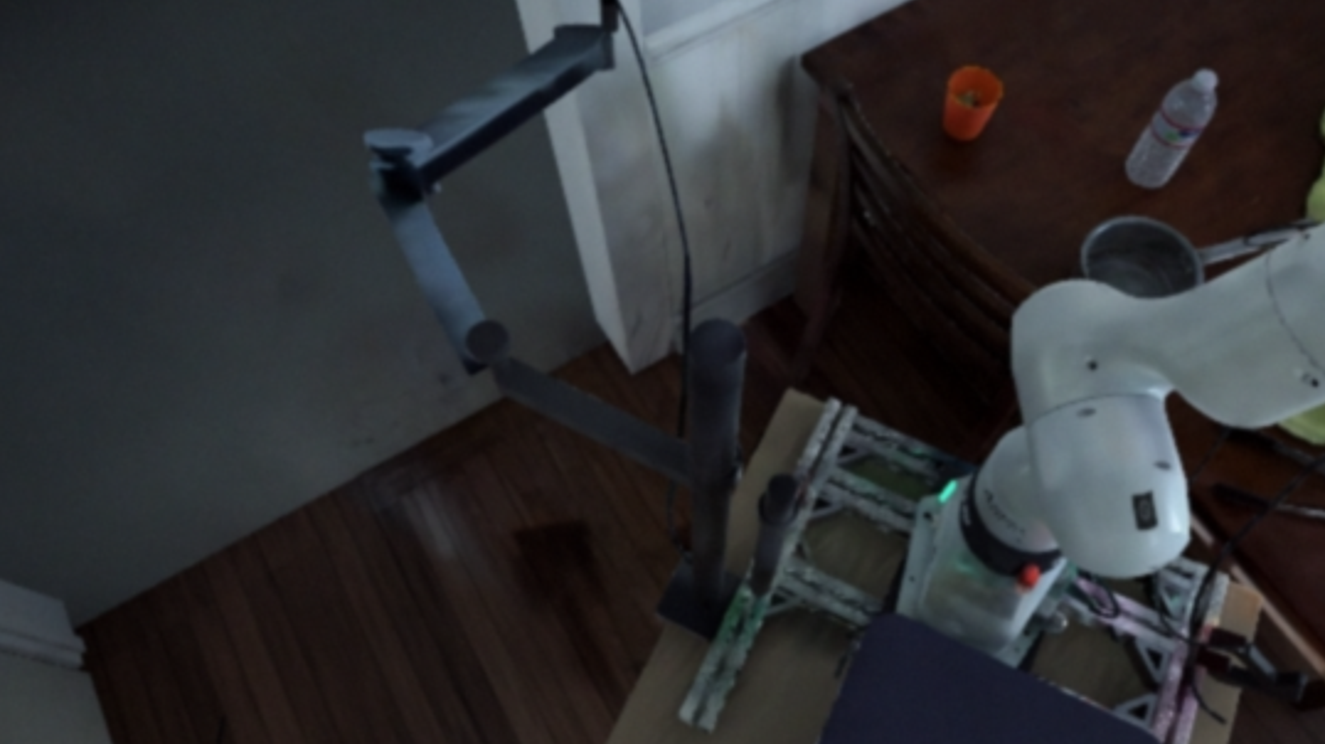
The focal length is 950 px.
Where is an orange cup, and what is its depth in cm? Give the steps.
Pixel: (981, 82)
Endpoints: (967, 140), (977, 69)
Apparent span = sqrt((977 - 967)^2 + (140 - 69)^2) = 72 px
Physical span: about 10.0 cm
Distance = focal length * physical span / apparent span = 950 * 10.0 / 72 = 131.9 cm
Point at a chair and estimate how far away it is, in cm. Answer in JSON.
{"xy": [937, 289], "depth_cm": 136.5}
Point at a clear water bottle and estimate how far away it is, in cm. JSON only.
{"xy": [1166, 126], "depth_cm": 126.7}
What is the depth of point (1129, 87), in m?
1.454
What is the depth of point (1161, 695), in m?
1.028
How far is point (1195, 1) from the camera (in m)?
1.528
